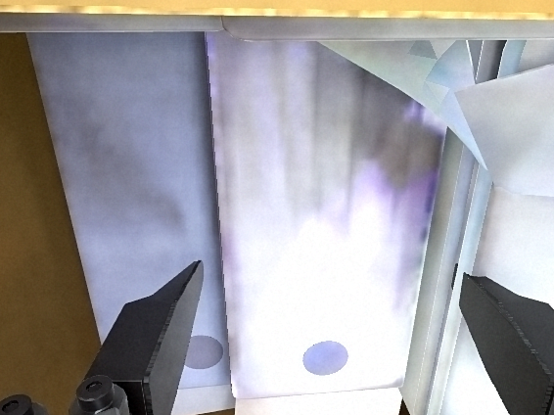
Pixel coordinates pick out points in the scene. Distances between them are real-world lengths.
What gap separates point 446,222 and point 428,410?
0.238ft

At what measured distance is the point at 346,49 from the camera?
117mm

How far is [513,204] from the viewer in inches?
4.81

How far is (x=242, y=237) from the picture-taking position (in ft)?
0.516

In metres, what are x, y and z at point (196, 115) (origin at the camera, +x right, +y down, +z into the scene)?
(-0.025, -0.029, 0.147)

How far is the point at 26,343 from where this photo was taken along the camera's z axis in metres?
0.171

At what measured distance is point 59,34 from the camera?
132 millimetres

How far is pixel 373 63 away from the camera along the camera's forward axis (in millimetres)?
116

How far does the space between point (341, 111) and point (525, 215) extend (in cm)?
5.9

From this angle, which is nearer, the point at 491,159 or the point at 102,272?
the point at 491,159

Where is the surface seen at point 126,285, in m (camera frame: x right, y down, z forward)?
(-0.056, 0.029, 0.174)

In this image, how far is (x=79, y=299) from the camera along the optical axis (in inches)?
8.91

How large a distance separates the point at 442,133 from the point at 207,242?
0.089 meters

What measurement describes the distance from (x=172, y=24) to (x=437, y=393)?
0.470 feet

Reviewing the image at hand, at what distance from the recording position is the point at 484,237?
12.7 cm

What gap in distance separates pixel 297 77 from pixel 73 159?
0.248 feet

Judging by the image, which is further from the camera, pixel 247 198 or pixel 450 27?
pixel 247 198

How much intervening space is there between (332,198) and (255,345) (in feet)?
0.224

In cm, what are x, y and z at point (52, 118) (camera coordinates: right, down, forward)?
(-6.8, -2.7, 14.3)

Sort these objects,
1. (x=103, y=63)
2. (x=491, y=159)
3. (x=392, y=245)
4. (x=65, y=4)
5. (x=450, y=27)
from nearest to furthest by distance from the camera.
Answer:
1. (x=65, y=4)
2. (x=450, y=27)
3. (x=491, y=159)
4. (x=103, y=63)
5. (x=392, y=245)

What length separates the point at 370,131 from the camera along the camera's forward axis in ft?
0.470

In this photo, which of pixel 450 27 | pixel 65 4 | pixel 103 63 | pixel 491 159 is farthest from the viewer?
pixel 103 63

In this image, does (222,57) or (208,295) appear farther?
(208,295)
